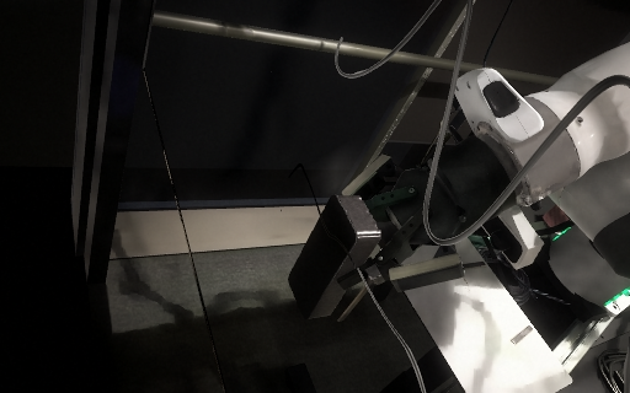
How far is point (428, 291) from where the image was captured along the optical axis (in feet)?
2.570

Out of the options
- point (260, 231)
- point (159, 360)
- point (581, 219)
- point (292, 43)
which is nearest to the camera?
point (581, 219)

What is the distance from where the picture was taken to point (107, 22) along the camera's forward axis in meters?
1.122

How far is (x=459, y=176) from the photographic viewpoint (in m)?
0.415

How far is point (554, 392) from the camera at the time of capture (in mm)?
733

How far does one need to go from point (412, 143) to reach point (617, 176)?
5.742ft

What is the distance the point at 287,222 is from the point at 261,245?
19.3cm

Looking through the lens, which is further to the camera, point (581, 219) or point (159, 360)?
point (159, 360)

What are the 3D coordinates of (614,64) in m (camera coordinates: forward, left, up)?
(0.411, -0.251, 0.111)

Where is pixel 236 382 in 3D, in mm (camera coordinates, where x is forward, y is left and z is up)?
(1608, 256, -610)

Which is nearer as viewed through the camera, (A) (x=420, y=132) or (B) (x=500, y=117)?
(B) (x=500, y=117)

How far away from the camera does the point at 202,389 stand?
1551mm

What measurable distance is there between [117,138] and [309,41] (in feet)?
1.934

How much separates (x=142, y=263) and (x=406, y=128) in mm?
1188

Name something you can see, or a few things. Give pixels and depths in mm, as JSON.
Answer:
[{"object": "grey rectangular block", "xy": [325, 294], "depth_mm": 447}, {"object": "cable coil", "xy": [622, 351], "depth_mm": 918}]

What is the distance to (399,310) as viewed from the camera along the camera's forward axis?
2084 millimetres

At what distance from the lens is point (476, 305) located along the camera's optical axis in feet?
2.619

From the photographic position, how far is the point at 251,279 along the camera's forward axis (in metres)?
1.908
